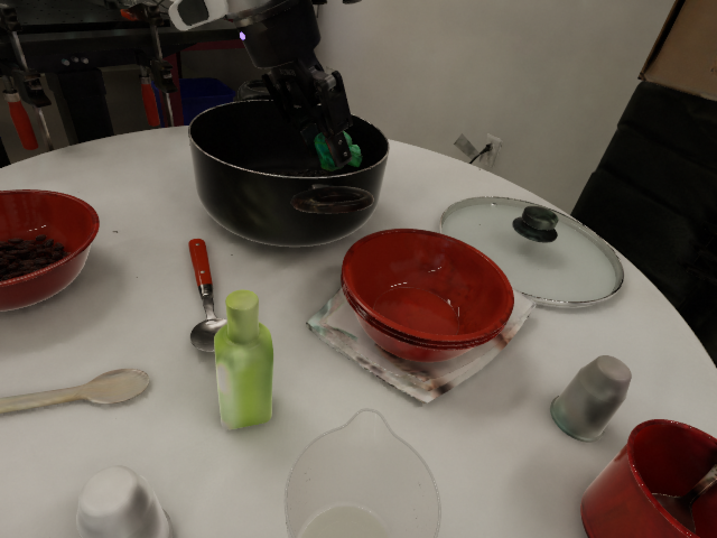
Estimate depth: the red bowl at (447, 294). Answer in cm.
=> 47.4
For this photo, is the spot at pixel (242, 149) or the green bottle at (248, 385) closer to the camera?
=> green bottle at (248, 385)
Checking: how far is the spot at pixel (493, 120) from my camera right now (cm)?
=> 160.1
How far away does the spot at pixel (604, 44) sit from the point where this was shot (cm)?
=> 127.2
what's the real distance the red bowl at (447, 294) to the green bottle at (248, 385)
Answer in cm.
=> 24.4
